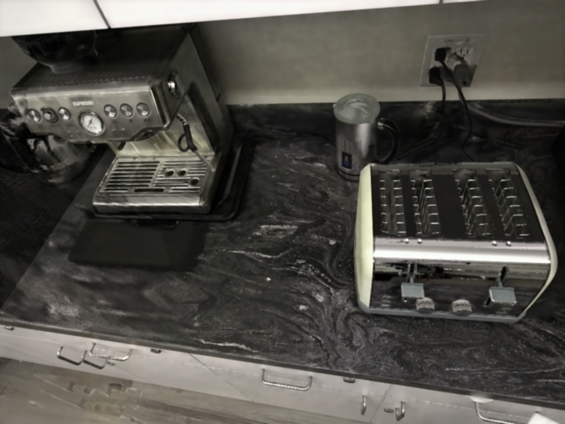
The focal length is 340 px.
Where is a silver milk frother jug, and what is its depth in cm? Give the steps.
Pixel: (351, 148)
Edges: (336, 145), (400, 144)
Apparent size = sqrt((400 - 336)^2 + (145 - 144)^2) = 64 px
Physical size: about 13.9 cm
Depth = focal length * physical size / apparent size = 340 * 13.9 / 64 = 73.8 cm
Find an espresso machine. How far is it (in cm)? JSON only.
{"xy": [139, 68], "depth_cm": 61.0}
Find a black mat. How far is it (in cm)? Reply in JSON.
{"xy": [106, 251], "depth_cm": 80.5}
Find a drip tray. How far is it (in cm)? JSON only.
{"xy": [193, 205], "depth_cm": 76.9}
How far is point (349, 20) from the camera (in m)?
0.694
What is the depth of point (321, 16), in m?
0.698
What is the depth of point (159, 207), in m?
0.789
